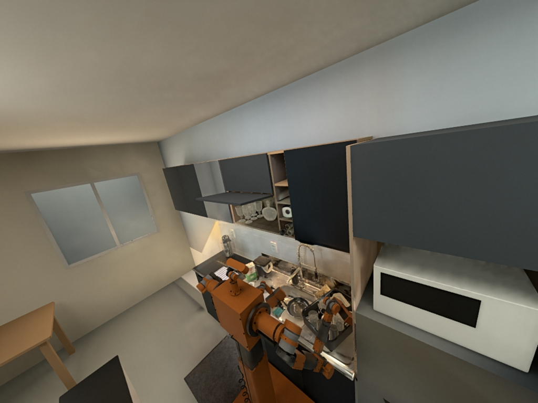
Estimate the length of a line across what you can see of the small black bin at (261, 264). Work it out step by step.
Actual span: about 22.4 cm
Edge pixels: (260, 256), (267, 275)
Span in pixels = sqrt((267 - 260)^2 + (275 - 256)^2) = 20 px
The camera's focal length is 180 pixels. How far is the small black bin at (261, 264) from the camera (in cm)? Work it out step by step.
Distance from the camera = focal length * actual span / span in pixels = 180 * 22.4 / 20 = 201.6 cm
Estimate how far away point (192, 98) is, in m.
1.281
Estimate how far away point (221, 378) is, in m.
1.856
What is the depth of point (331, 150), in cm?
95.3
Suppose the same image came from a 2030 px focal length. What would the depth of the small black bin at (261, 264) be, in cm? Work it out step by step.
Distance from the camera = focal length * actual span / span in pixels = 2030 * 22.4 / 20 = 2273.6 cm
